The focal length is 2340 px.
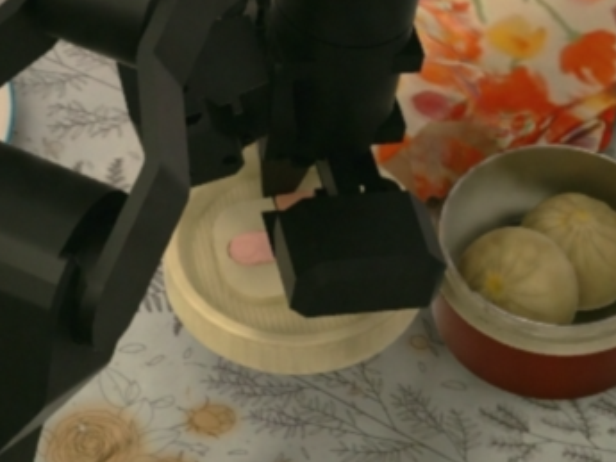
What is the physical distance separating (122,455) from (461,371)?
0.539ft

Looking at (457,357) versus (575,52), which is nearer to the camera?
(457,357)

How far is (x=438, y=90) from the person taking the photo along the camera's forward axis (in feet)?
3.732

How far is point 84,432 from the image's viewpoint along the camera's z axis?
107.7 centimetres

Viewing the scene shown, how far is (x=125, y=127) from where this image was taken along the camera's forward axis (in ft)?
3.927

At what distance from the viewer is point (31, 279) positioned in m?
0.661

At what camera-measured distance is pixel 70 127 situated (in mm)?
1196

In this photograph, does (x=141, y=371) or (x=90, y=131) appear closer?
(x=141, y=371)

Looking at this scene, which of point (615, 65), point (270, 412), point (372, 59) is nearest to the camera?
point (372, 59)

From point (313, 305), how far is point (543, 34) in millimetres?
346

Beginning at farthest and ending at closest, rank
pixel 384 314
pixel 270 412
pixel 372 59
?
pixel 270 412, pixel 384 314, pixel 372 59

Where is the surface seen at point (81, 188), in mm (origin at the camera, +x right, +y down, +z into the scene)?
(-65, -12, 675)

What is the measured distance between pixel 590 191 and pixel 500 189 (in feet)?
0.143

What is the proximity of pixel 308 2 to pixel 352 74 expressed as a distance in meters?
0.038

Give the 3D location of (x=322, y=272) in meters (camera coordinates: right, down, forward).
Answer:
(0.006, 0.016, 0.902)

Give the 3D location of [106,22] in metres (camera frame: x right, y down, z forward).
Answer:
(-0.060, -0.062, 0.690)

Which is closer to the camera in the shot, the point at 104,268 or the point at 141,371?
the point at 104,268

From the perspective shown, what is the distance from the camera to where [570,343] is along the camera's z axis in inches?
41.67

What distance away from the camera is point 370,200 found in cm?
92.6

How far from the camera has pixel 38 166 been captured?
2.234 feet

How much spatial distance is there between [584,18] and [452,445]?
0.260 meters

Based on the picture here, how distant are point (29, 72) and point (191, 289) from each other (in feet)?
0.833

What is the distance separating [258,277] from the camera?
40.12 inches
